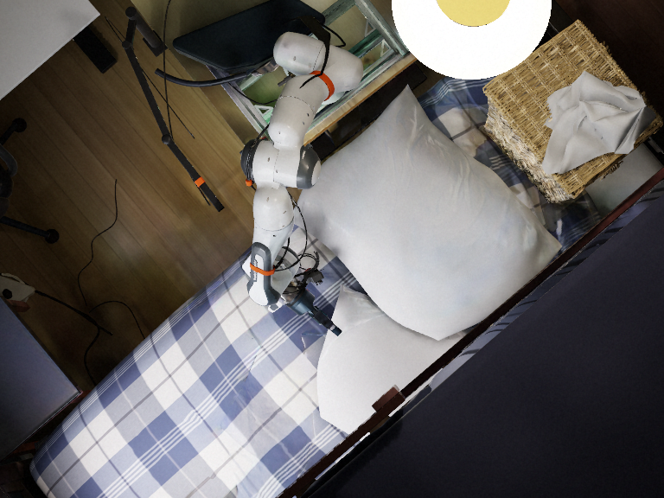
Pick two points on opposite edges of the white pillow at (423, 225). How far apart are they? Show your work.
Actual size ≈ 50.5 cm
Edges: (362, 286), (484, 165)
Size in the image = √((484 - 362)² + (286 - 165)²) = 172 px
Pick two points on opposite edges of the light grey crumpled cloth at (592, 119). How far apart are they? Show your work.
Actual size ≈ 21.7 cm
Edges: (579, 76), (603, 154)
Size in the image = √((603 - 579)² + (154 - 76)²) = 82 px
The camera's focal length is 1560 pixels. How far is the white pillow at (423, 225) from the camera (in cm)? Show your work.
Depth = focal length · actual size / size in the image = 1560 · 50.5 / 172 = 458.0 cm
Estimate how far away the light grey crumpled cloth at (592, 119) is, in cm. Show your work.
Depth = focal length · actual size / size in the image = 1560 · 21.7 / 82 = 412.8 cm
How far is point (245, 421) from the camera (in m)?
4.666
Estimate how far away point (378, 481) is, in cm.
359.4
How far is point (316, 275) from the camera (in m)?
4.509
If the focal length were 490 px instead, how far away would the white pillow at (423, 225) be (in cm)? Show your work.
Depth = focal length · actual size / size in the image = 490 · 50.5 / 172 = 143.9 cm
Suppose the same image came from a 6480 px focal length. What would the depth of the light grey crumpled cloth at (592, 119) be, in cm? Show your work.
Depth = focal length · actual size / size in the image = 6480 · 21.7 / 82 = 1714.8 cm
